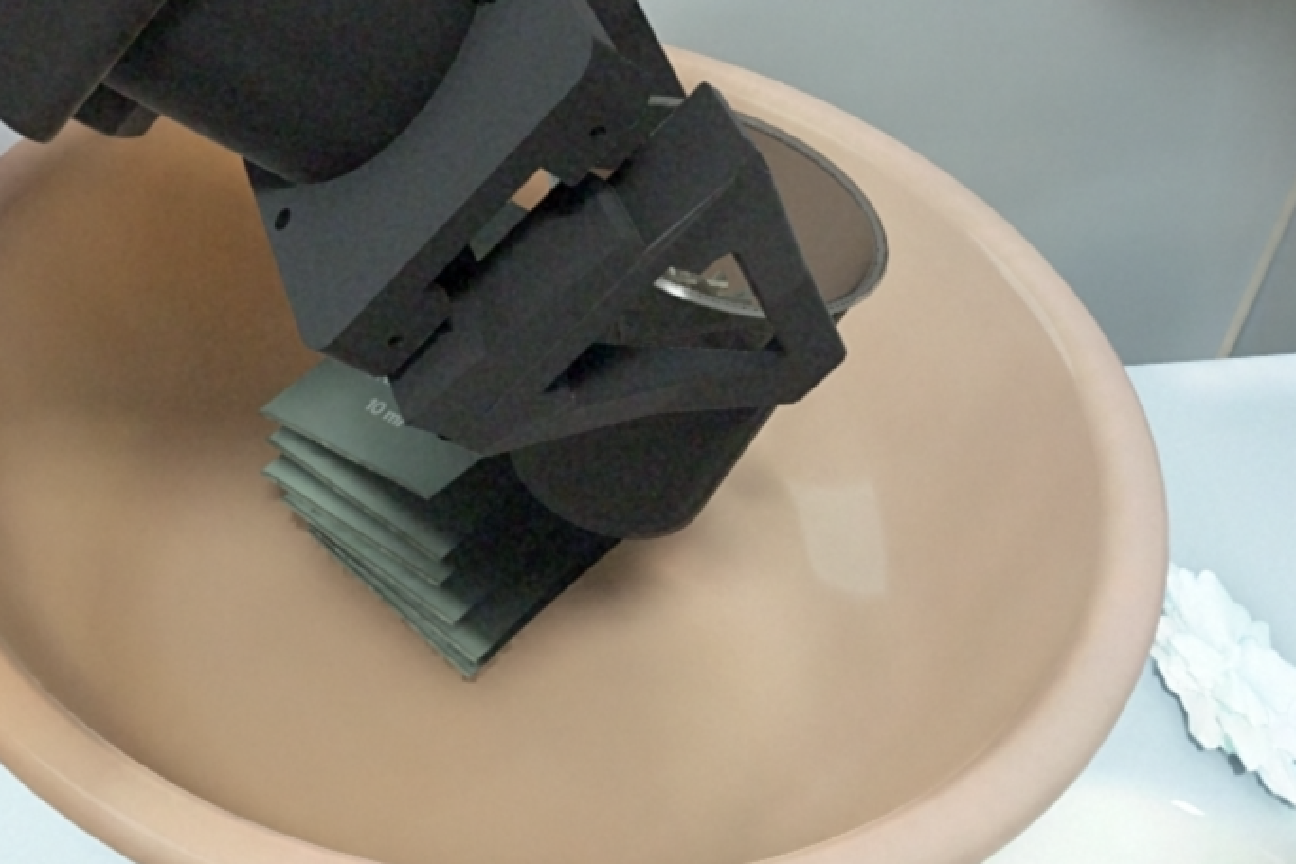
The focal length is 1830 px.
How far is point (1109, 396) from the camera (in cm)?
43.8
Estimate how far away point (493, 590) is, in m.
0.48
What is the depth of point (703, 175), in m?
0.27
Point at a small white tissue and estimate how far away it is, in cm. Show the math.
Pixel: (1215, 637)
Endpoints: (1190, 720), (1276, 653)
Span in the image = sqrt((1276 - 1190)**2 + (720 - 653)**2) = 109 px
Real span ~ 3.0 cm
Distance = focal length * real span / span in the image = 1830 * 3.0 / 109 = 50.4 cm
